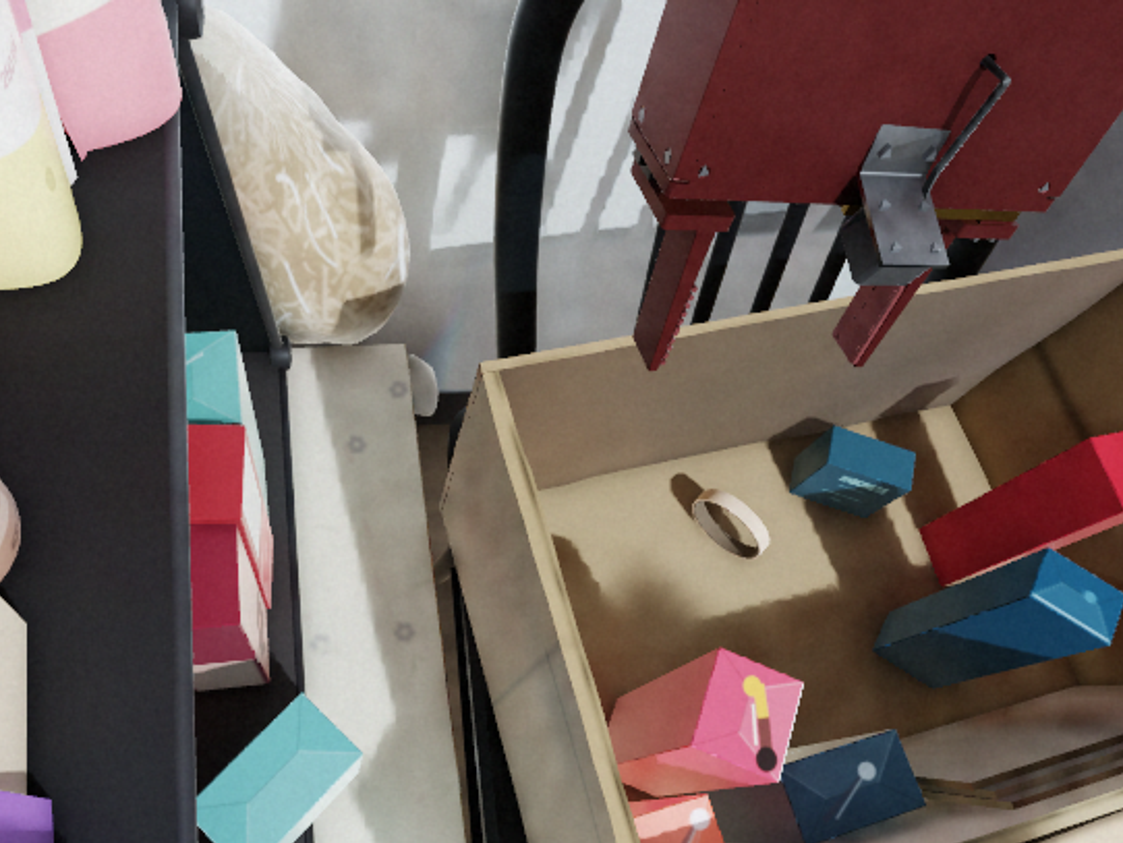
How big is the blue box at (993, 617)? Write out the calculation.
Real span ≈ 18.3 cm
Opposite edges: (874, 647), (1114, 587)
Apparent span = sqrt((1114 - 874)^2 + (647 - 587)^2) = 247 px
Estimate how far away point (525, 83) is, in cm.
53.1
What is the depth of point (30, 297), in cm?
36.2
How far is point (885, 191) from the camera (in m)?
0.31
